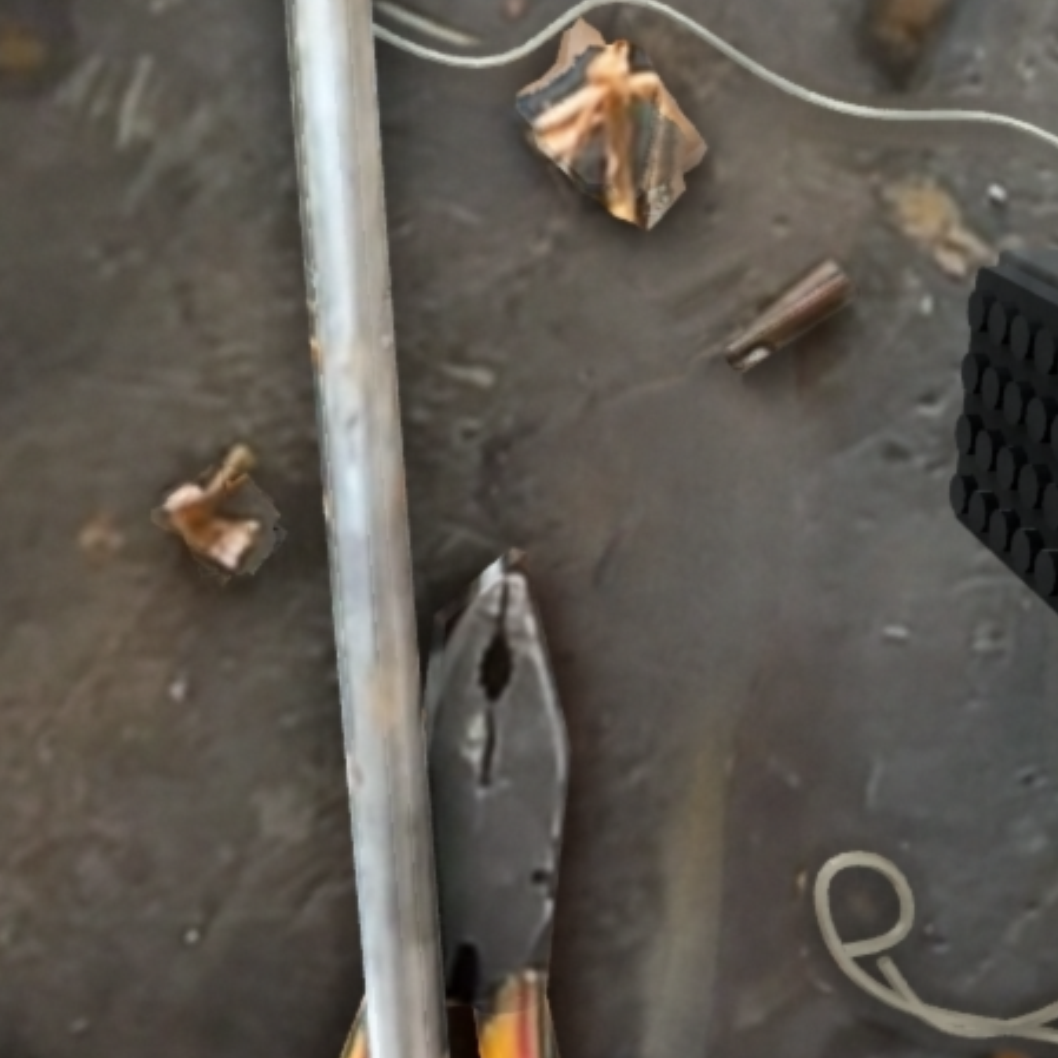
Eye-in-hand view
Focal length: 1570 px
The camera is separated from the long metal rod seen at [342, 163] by 10 inches.
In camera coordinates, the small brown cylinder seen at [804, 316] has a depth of 11 inches.
